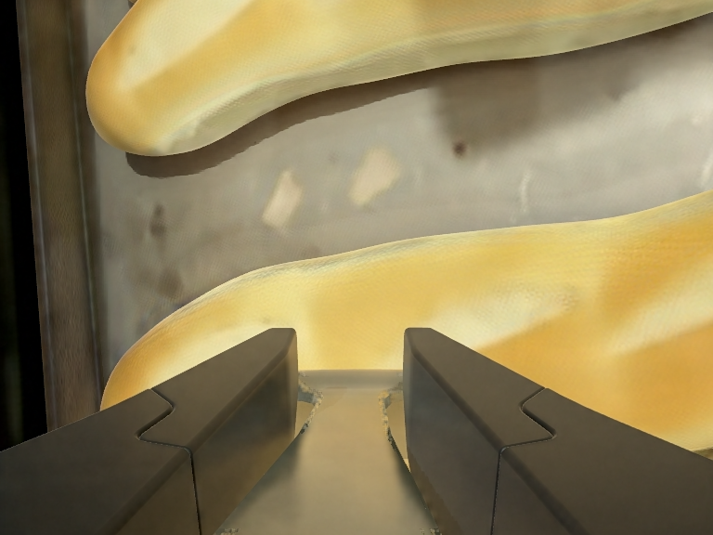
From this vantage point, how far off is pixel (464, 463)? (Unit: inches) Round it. Its depth is about 3 inches.
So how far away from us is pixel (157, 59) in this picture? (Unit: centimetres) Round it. 34 centimetres, roughly.
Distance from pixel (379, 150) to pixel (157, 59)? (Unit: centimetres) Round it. I get 10 centimetres.
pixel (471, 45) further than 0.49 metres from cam Nope.
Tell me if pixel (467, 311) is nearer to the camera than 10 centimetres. Nope.
